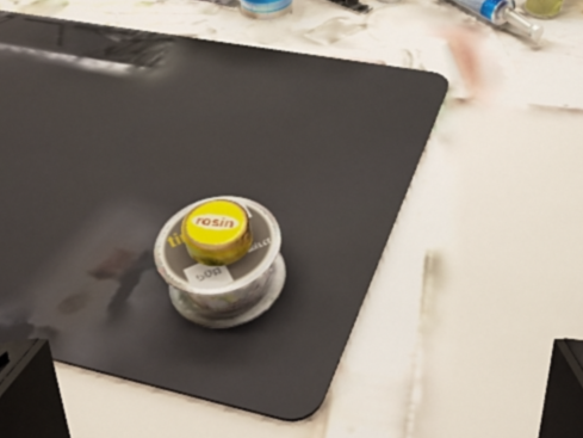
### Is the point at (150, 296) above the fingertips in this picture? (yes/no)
yes

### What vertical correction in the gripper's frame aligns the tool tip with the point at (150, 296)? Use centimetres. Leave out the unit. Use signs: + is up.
-9

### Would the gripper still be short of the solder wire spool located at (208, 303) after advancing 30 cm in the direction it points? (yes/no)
no

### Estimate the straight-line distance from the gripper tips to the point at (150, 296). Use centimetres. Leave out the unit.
22

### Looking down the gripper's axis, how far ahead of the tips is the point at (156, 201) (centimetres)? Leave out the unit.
23

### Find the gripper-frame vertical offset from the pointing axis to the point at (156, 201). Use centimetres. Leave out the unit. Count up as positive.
-6

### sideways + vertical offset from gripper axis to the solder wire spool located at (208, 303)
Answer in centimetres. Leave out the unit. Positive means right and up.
-6, -9

